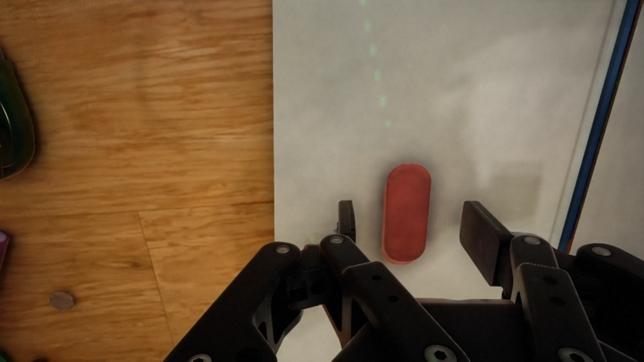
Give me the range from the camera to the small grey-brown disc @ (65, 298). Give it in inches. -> 9.5
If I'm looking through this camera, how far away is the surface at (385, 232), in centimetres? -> 17.2
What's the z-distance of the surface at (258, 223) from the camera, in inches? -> 8.6
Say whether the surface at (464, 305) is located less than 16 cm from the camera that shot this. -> yes
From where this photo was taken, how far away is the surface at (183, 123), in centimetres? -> 20.1
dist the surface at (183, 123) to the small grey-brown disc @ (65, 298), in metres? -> 0.159
